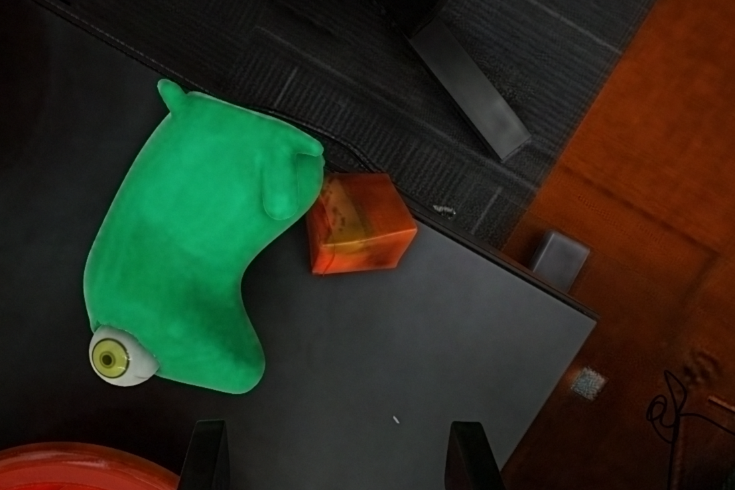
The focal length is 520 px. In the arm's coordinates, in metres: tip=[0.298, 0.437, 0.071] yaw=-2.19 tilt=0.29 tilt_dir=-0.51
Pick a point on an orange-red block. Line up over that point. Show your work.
Orange-red block: at (355, 240)
Going straight down, the gripper lands at: (331, 294)
Offset right in the picture ≈ 0.009 m
Offset up in the picture ≈ 0.034 m
Picture right, in the arm's axes = (cos(yaw), sin(yaw)) = (cos(-2.19), sin(-2.19)) = (-0.580, -0.814)
Picture up, in the arm's axes = (-sin(yaw), cos(yaw)) = (0.814, -0.580)
Move = offset right × picture right + offset up × picture up = 0.009 × (-0.580, -0.814) + 0.034 × (0.814, -0.580) = (0.022, -0.027) m
Goal = tip + move = (0.298, 0.437) + (0.022, -0.027) = (0.320, 0.410) m
Length of the move = √(0.022² + (-0.027)²) = 0.035 m
Lined up before moving (within 0.02 m)? 0.035 ≥ 0.02, so no
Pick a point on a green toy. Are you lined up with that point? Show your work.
Green toy: at (200, 333)
Going straight down, the gripper lands at: (331, 294)
Offset right in the picture ≈ -0.050 m
Offset up in the picture ≈ 0.001 m
Picture right, in the arm's axes = (cos(yaw), sin(yaw)) = (cos(-2.19), sin(-2.19)) = (-0.580, -0.814)
Picture up, in the arm's axes = (-sin(yaw), cos(yaw)) = (0.814, -0.580)
Move = offset right × picture right + offset up × picture up = -0.050 × (-0.580, -0.814) + 0.001 × (0.814, -0.580) = (0.030, 0.040) m
Goal = tip + move = (0.298, 0.437) + (0.030, 0.040) = (0.328, 0.477) m
Length of the move = √(0.030² + 0.040²) = 0.050 m
Lined up (within 0.02 m)? 0.050 ≥ 0.02, so no
